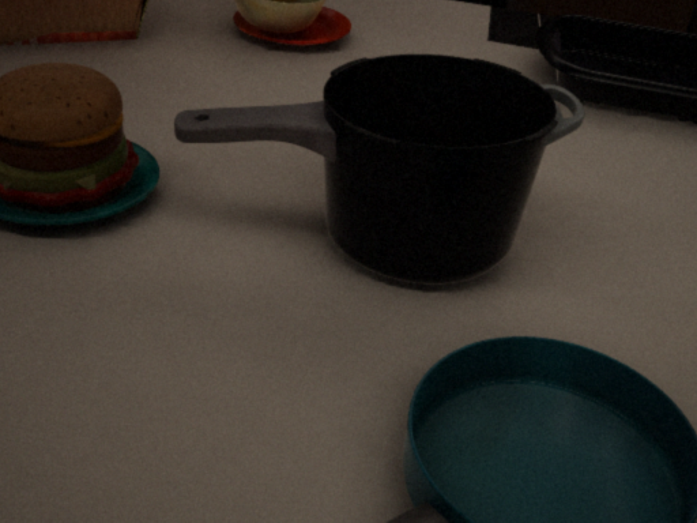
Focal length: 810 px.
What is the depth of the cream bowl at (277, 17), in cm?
65.9
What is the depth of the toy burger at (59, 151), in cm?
41.6
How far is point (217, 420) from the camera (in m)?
0.327
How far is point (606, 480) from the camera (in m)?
0.323
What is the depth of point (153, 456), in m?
0.307
